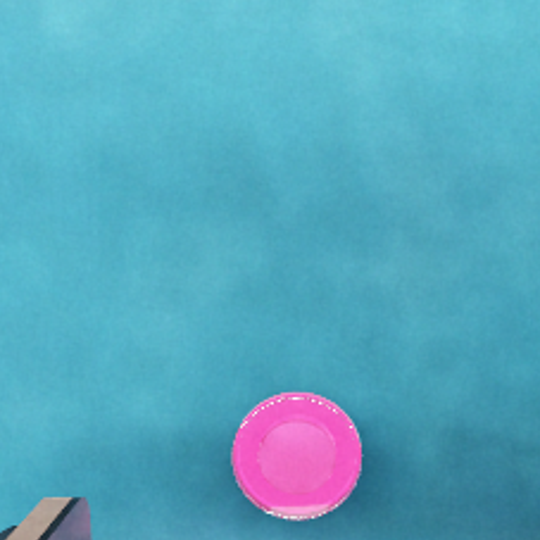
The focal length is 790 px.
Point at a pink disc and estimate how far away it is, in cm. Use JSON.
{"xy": [286, 431], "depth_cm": 17.9}
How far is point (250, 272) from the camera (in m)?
0.18
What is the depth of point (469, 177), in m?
0.18
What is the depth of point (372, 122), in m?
0.18
